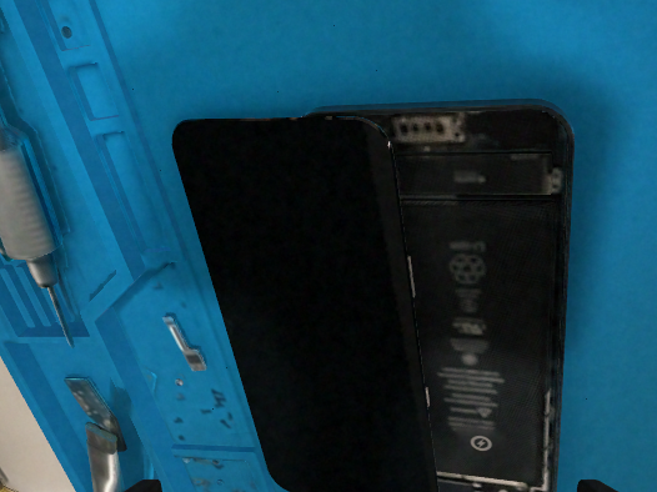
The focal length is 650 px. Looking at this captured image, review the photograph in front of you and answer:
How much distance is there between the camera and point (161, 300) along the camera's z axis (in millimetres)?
209

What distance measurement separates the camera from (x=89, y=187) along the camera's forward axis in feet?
0.60

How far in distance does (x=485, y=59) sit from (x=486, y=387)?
0.09 m

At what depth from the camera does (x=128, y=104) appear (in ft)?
0.57

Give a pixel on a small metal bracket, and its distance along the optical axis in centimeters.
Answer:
(192,362), 21.5 centimeters

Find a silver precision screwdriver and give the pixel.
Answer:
(16, 186)

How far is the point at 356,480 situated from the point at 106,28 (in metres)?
0.15

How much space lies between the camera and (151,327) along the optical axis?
216 millimetres

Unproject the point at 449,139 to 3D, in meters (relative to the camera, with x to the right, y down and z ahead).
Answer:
(0.028, -0.025, 0.150)

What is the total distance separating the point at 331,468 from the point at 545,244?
0.10 m

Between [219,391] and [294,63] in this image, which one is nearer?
[294,63]

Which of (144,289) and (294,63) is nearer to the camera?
(294,63)

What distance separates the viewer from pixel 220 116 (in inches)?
6.69

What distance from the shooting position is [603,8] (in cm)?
13.1

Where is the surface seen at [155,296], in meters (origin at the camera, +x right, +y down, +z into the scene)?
(-0.055, 0.016, 0.209)

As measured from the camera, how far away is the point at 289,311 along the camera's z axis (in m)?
0.18

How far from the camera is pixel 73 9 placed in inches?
6.60

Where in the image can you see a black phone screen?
(344,250)

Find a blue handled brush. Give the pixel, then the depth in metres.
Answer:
[113, 475], 0.214 metres

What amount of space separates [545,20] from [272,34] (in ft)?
0.20

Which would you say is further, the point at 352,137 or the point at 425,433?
the point at 425,433
